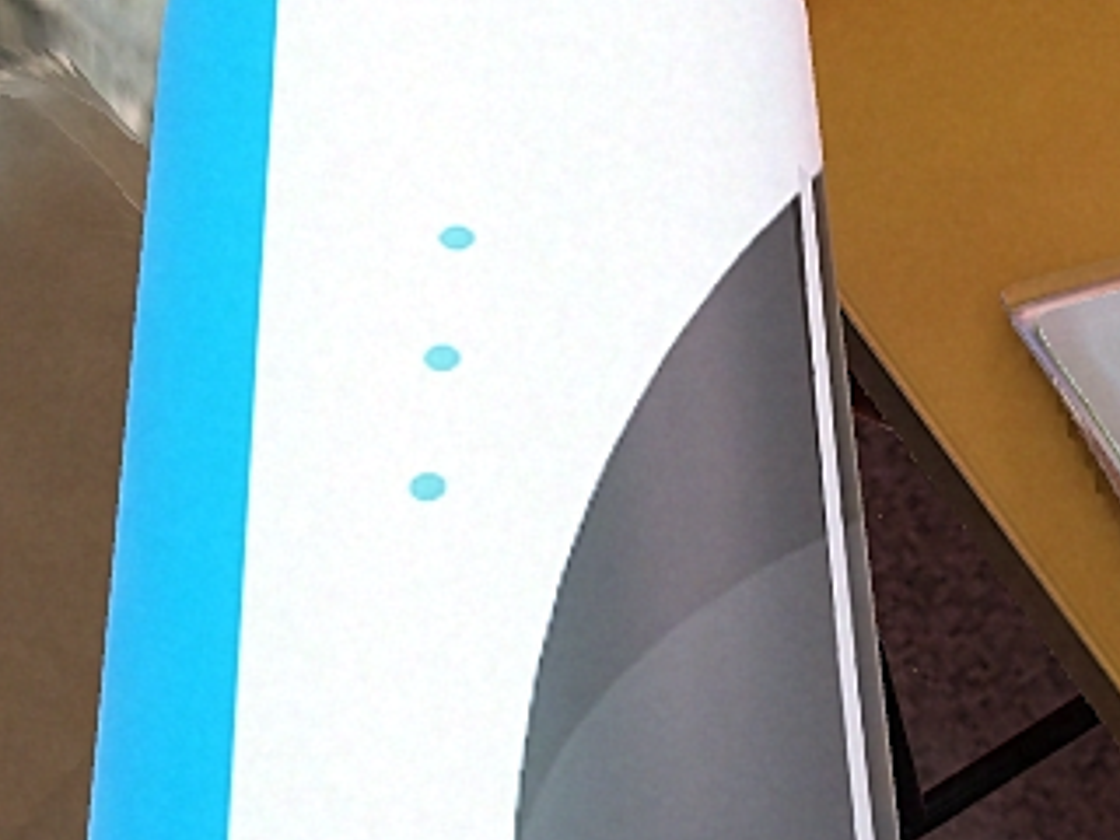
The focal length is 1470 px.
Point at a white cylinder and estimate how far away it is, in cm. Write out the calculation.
Location: (432, 169)
Opposite edges: (116, 519), (864, 519)
Span in the image = 864 - 116 = 748 px
Actual span ~ 4.3 cm
Distance from the camera = focal length * actual span / span in the image = 1470 * 4.3 / 748 = 8.5 cm
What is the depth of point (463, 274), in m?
0.079
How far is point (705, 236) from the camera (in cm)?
8.4
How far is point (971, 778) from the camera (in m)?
0.773
